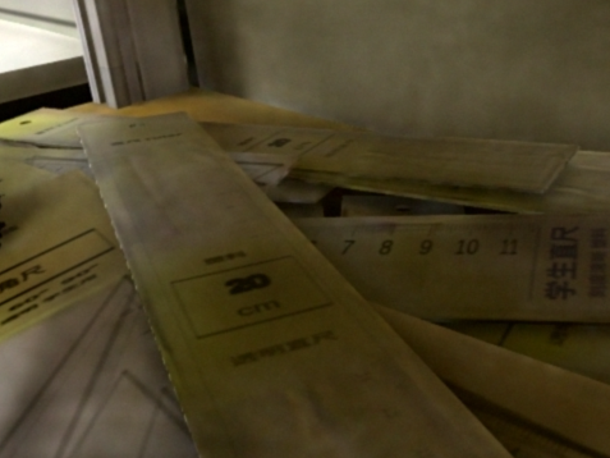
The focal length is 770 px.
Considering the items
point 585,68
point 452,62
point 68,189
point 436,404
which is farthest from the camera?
point 452,62

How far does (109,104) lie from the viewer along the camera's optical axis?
15.93 inches

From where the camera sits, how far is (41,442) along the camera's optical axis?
0.131 meters

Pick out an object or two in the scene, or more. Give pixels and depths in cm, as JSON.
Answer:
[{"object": "short ruler", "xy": [494, 268], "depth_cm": 16.7}, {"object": "long ruler packet", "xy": [297, 438], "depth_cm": 10.8}]

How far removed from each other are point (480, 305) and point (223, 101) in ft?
0.854

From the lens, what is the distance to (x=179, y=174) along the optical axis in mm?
216

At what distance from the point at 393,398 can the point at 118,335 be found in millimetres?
62

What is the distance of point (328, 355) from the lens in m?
0.127

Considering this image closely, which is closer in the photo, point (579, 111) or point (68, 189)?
point (68, 189)

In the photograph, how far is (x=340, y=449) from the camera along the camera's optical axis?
0.345ft

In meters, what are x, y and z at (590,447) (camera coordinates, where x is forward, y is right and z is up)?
(0.107, 0.041, -0.031)

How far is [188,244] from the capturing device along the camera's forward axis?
0.172 meters

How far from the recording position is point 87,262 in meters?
0.183

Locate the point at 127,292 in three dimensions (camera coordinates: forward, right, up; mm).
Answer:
(166, -36, -13)

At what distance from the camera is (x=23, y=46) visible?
17.97 inches

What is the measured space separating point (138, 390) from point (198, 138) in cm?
12.5

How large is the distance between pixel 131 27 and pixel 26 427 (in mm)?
292
